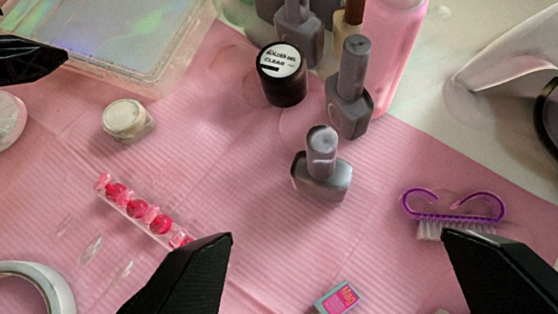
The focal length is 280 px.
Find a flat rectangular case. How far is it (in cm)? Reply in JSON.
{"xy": [143, 3], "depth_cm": 22.4}
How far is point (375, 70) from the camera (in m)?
0.172
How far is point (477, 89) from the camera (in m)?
0.210
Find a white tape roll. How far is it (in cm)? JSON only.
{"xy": [41, 276], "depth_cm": 17.9}
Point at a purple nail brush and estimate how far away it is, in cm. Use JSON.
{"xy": [425, 228], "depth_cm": 17.7}
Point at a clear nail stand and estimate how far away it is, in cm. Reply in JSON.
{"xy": [152, 225], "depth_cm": 18.3}
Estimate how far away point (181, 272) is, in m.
0.069
